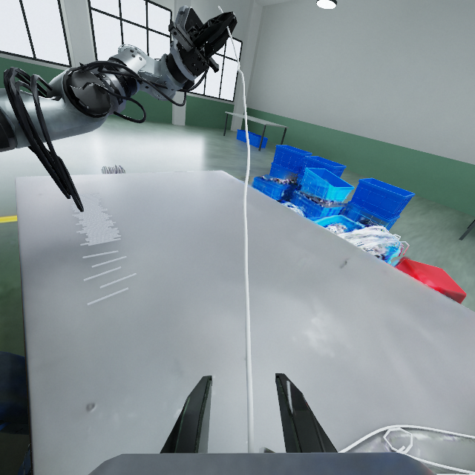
[request] Give me the side offset to the spot at (x=23, y=72), measured from the fingertips. [centimeters]
[reply] left: 26.9 centimeters
[request] Is the spot at (x=42, y=109) positioned to the left or right of the gripper in this frame?
[reply] left
[request] How long is a straight line from the fingertips to the spot at (x=33, y=122), in centimeters?
[reply] 37.2 centimeters
[request] Is the spot at (x=42, y=109) beyond where the jaws end up after a 11 centimeters advance along their pointing direction?
[reply] yep
